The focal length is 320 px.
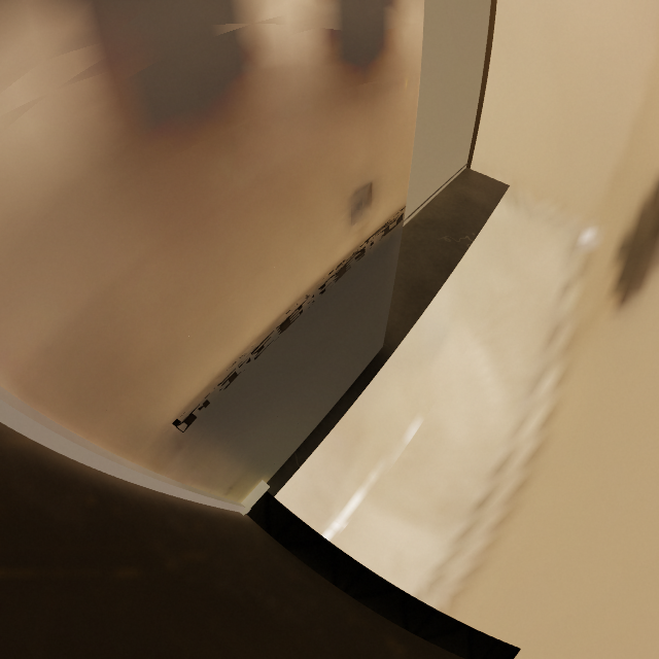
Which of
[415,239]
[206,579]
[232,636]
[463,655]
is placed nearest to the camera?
[232,636]

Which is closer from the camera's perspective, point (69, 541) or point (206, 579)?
point (69, 541)

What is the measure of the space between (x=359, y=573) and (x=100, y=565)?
1.267m

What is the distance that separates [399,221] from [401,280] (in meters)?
1.051

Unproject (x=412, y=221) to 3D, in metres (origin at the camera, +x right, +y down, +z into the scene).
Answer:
(0.687, -0.892, 2.504)

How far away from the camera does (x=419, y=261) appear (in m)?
2.223

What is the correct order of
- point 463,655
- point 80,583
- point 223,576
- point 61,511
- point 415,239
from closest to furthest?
point 80,583
point 61,511
point 223,576
point 463,655
point 415,239

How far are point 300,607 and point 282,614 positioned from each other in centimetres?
14.6

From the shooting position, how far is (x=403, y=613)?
0.999 metres

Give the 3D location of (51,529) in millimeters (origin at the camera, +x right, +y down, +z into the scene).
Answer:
(-309, 223, 212)

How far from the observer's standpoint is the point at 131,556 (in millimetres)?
310

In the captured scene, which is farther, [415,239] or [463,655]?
[415,239]

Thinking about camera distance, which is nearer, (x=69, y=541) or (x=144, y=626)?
(x=144, y=626)

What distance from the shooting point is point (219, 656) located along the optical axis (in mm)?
231

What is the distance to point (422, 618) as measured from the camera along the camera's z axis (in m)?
0.973

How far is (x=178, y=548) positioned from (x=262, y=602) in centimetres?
21.2

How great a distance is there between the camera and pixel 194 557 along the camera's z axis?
1.558 feet

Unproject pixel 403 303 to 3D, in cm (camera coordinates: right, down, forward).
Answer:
(46.7, -16.7, 199.9)

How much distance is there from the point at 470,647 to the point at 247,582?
1239 mm

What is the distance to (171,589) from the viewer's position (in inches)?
12.28

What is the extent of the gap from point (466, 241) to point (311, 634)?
101.76 inches

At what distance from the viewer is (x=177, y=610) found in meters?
0.274

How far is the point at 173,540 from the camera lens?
0.477m
